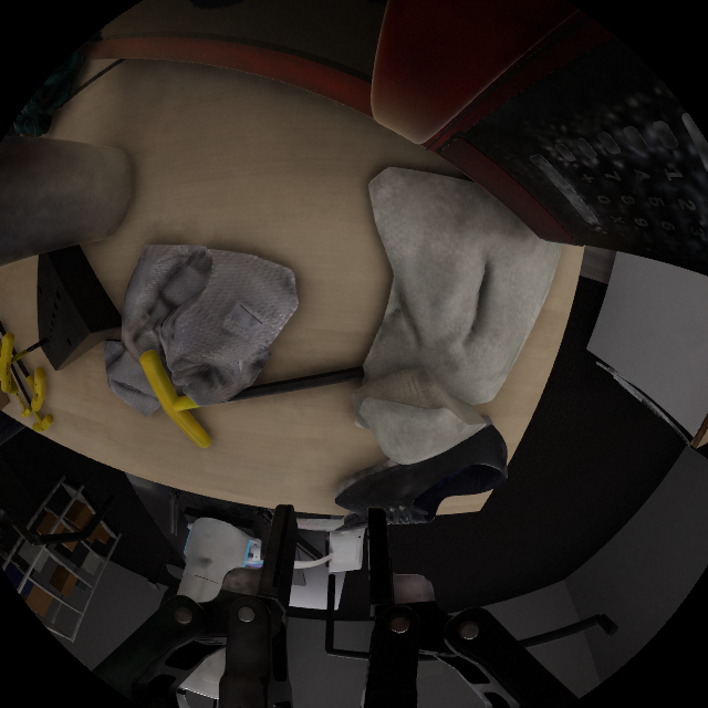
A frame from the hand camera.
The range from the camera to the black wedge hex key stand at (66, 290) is 17.2 cm.
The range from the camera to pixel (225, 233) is 20.7 cm.
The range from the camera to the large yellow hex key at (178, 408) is 25.1 cm.
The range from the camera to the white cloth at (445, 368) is 22.1 cm.
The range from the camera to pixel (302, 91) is 15.6 cm.
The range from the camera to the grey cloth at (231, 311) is 19.8 cm.
